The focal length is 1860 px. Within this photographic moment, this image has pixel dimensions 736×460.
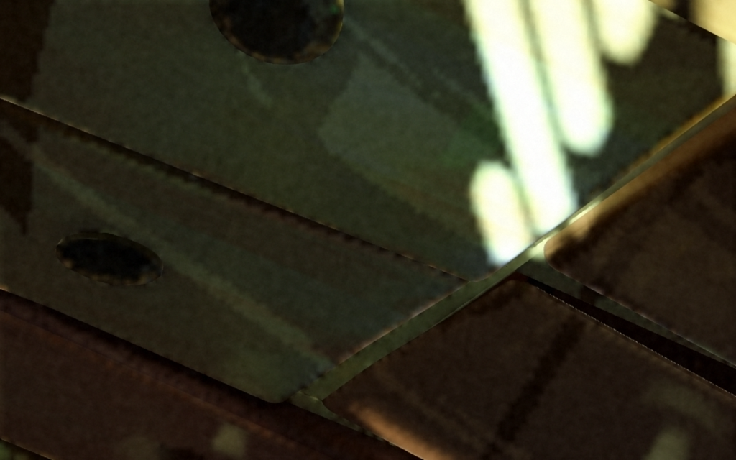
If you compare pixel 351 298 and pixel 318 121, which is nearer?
pixel 318 121

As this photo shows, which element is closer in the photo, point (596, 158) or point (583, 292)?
point (596, 158)

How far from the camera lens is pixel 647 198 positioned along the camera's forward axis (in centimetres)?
44.4

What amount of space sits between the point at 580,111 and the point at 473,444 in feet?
0.77

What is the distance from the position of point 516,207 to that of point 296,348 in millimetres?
151

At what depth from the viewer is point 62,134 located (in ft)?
1.57

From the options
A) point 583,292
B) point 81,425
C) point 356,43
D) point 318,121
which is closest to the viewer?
point 356,43

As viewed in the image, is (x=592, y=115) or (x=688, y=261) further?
(x=688, y=261)

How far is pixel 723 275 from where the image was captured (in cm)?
46.2

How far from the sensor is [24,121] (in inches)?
18.89

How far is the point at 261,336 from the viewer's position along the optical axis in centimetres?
57.7

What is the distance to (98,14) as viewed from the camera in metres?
0.41

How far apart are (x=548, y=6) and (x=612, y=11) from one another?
1.3 centimetres

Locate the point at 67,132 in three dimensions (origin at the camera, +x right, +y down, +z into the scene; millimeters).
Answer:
(-77, -25, 479)

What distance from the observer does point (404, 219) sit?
1.521 ft

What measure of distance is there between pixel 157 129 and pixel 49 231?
0.10 metres

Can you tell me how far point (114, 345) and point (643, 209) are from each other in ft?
0.77

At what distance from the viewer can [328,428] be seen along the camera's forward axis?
0.64 m

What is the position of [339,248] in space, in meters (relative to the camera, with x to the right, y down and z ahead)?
(-0.008, 0.005, 0.502)

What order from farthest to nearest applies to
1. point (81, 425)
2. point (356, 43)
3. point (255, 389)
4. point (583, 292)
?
point (81, 425)
point (255, 389)
point (583, 292)
point (356, 43)

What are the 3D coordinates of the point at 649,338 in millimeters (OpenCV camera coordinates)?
(103, 40, 684)

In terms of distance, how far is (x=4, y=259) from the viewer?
0.58 meters

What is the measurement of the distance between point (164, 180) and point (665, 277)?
0.13 metres
